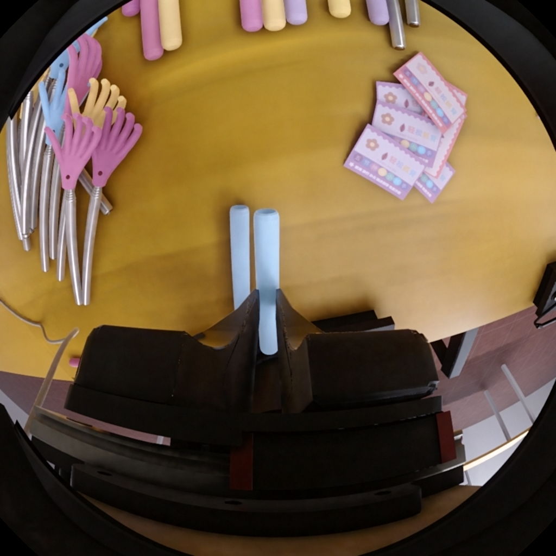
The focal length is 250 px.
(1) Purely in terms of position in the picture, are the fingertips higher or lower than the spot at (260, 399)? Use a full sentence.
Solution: The fingertips are higher in the picture.
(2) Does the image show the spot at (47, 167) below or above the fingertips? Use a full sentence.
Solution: In the image, the spot at (47, 167) is above the fingertips.
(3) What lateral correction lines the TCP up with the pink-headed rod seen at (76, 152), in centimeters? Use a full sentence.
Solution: Relative to the jaws, the side-to-side position of the pink-headed rod seen at (76, 152) is 12.8 cm left.
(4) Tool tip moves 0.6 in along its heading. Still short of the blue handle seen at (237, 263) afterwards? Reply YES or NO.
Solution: YES
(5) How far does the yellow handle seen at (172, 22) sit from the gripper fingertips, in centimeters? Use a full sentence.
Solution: The Euclidean distance from the gripper fingertips to the yellow handle seen at (172, 22) is 18.0 cm.
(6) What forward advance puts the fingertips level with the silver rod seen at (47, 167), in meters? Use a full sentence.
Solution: The approach depth from the fingertips to the silver rod seen at (47, 167) is about 0.061 m.
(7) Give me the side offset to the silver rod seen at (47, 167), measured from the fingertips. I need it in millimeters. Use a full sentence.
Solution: The left/right gap between the gripper fingers and the silver rod seen at (47, 167) measures 173 mm left.
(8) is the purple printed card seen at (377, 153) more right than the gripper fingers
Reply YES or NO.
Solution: YES
